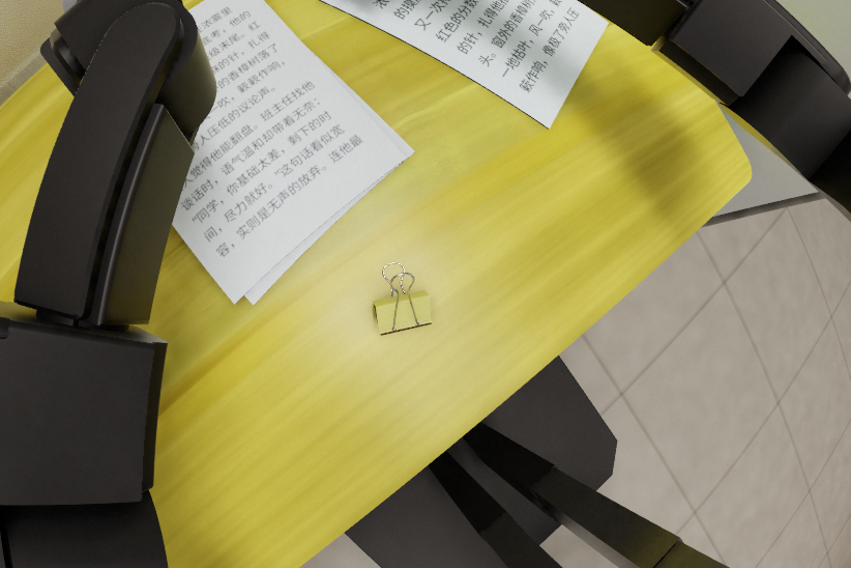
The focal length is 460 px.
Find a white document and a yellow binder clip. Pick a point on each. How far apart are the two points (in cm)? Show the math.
White document: at (268, 280), depth ≈ 37.0 cm
Yellow binder clip: at (388, 310), depth ≈ 39.2 cm
Difference across the image ≈ 11.0 cm
Depth difference = 39.2 - 37.0 = 2.2 cm
Total distance = sqrt(difference across the image^2 + depth difference^2) = sqrt(11.0^2 + 2.2^2) = 11.2 cm
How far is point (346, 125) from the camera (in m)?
0.384
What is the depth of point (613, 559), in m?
0.471
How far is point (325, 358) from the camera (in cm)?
39.1
